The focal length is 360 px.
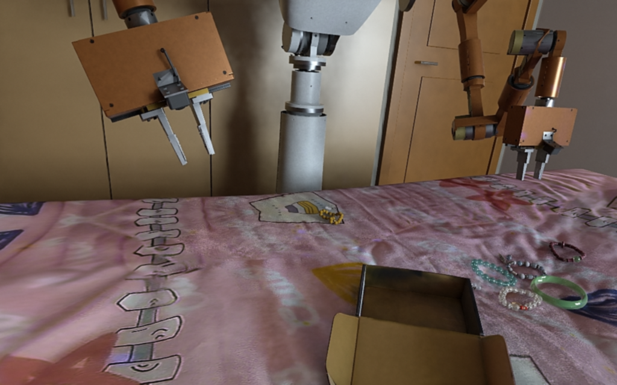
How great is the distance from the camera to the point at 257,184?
165.9 cm

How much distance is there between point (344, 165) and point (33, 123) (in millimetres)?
1272

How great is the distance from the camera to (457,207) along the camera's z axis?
2.937 feet

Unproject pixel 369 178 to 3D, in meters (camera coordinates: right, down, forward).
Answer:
(0.310, -0.073, 1.834)

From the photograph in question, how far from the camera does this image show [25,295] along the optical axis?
0.467 meters

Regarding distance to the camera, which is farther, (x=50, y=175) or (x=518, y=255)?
(x=50, y=175)

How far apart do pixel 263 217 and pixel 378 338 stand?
424mm

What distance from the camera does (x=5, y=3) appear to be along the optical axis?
1175 millimetres

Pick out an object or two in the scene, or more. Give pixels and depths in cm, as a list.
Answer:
- grey bead bracelet (513, 262): 65.1 cm
- dark red bead bracelet (575, 258): 66.0 cm
- white bead bracelet (507, 304): 54.0 cm
- green jade bangle (579, 291): 57.6 cm

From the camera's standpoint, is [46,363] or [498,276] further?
[498,276]

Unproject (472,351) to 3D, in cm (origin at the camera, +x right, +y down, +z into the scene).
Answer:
(18.4, 17.9, 40.2)

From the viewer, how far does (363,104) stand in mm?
1688

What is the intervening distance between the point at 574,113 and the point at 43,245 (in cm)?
107.7

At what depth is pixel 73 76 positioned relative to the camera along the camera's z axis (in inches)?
51.16

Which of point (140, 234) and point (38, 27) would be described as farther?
point (38, 27)

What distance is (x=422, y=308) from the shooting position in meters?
0.507

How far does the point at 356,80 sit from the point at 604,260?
3.960 ft

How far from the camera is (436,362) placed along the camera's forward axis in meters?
0.394
